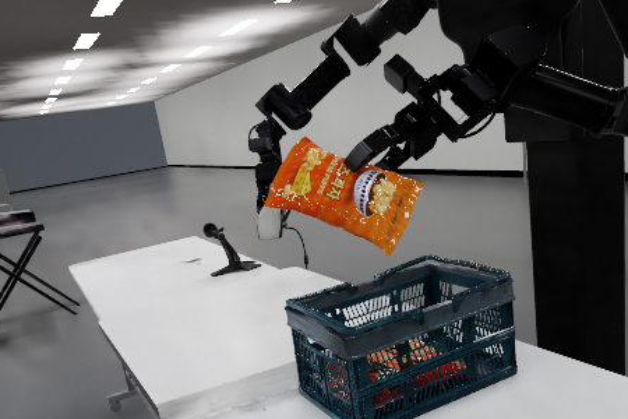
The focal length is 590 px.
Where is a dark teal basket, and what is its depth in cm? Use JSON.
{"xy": [480, 376], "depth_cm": 94.5}
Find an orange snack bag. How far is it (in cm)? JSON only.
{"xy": [384, 215], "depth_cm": 91.1}
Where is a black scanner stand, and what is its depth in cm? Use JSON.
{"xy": [233, 266], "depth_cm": 206.0}
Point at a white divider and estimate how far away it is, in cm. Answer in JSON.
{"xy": [201, 400], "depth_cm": 95.2}
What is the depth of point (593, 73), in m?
1.251
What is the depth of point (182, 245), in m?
2.703
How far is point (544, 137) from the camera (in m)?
1.288
